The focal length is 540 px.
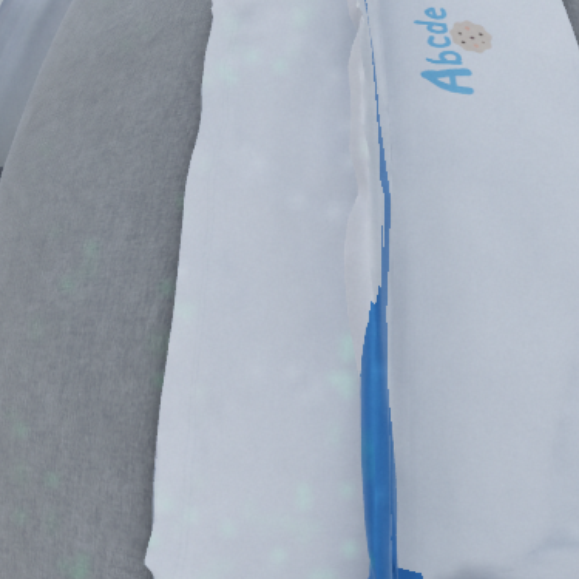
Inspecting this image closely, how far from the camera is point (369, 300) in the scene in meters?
0.11

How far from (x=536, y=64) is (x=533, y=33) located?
23mm

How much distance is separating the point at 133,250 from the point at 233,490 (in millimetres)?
131

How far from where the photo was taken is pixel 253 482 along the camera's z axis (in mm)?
202

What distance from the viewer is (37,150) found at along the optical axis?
0.34 meters

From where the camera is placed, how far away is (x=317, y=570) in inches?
7.23

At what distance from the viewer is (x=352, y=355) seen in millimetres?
212

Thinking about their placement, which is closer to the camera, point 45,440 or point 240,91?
point 45,440

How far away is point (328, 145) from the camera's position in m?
0.25

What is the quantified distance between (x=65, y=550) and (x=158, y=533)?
0.07 meters

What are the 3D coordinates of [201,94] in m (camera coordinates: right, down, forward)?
(-0.051, -0.109, 0.290)

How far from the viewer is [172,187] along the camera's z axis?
0.897 feet

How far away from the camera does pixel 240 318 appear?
23.0 centimetres

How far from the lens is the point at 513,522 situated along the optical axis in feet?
0.56

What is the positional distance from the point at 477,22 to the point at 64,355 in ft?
0.89

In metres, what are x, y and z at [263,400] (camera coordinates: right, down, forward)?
(-0.011, 0.044, 0.213)

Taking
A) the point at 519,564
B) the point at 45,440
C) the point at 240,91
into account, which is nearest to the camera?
the point at 519,564

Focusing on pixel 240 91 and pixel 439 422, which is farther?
pixel 240 91

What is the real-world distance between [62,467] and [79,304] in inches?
3.29

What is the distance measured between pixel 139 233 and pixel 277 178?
7.7 centimetres

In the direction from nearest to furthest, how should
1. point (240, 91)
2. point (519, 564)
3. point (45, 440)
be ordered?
point (519, 564), point (45, 440), point (240, 91)

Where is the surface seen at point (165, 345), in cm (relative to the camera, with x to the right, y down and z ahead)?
(-5.7, 2.5, 24.3)
